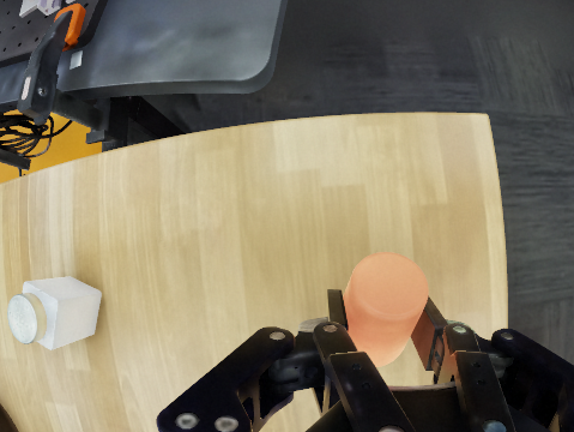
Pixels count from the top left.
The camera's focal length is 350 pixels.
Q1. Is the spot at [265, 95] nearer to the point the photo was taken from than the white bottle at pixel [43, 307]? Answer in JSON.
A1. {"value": false}

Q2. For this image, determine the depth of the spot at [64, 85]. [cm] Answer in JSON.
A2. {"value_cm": 24.1}

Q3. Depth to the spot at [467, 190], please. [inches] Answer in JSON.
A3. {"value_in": 8.2}

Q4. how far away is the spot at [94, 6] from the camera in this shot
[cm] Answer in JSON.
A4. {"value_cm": 23.2}

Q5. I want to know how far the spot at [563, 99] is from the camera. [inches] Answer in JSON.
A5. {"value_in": 35.6}

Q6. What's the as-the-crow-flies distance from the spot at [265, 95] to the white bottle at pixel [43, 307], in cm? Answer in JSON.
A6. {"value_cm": 93.1}

